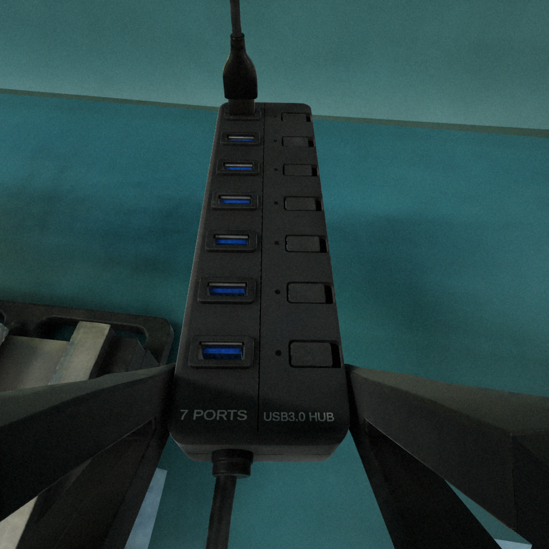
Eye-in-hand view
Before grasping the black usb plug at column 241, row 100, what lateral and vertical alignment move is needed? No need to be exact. 1 cm to the left and 10 cm up should do it.
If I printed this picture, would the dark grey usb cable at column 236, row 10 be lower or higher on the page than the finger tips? In the picture, the dark grey usb cable at column 236, row 10 appears higher than the finger tips.
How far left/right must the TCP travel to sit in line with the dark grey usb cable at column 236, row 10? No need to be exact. 1 cm to the left, roughly.
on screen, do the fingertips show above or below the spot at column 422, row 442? The fingertips appear above the spot at column 422, row 442 in the picture.
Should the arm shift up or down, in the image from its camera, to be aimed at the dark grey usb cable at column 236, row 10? Move up in the image.
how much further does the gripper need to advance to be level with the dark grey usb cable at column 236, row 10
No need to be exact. Approx. 5 cm.
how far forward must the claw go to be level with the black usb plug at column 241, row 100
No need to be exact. About 8 cm, forward only.
